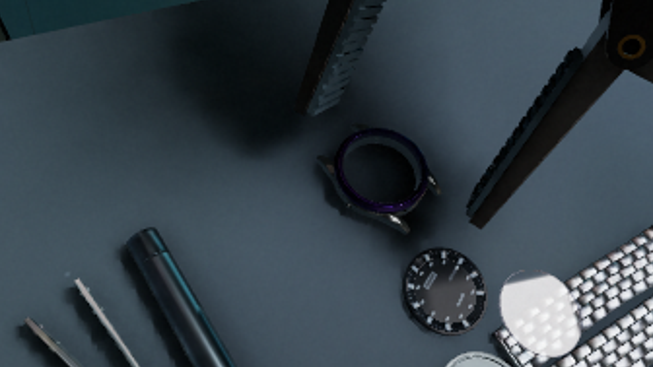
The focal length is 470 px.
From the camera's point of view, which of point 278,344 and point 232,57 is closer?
point 278,344

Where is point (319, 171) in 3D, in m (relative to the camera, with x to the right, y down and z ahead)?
(-0.002, -0.006, 0.195)

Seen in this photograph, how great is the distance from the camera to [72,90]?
20.0 cm

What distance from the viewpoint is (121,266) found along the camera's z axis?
170 millimetres

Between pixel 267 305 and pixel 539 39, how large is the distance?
0.652 feet

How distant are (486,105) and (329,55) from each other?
10.3 centimetres

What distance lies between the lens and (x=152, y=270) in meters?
0.160

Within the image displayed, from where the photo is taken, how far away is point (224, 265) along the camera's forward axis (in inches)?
6.86

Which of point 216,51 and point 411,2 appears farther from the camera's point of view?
point 411,2

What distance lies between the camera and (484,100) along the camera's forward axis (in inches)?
8.77

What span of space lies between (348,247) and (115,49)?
0.138 metres

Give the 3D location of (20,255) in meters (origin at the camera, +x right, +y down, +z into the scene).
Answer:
(-0.104, 0.024, 0.168)

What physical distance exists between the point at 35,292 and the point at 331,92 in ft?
0.394

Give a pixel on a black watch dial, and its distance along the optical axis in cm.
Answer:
[461, 301], 17.5 cm

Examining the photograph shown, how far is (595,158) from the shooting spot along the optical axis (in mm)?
214

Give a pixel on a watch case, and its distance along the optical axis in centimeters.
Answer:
[424, 175], 18.7 centimeters

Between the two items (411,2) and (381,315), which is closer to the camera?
(381,315)

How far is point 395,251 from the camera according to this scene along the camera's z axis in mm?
183

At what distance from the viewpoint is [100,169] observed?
18.5cm
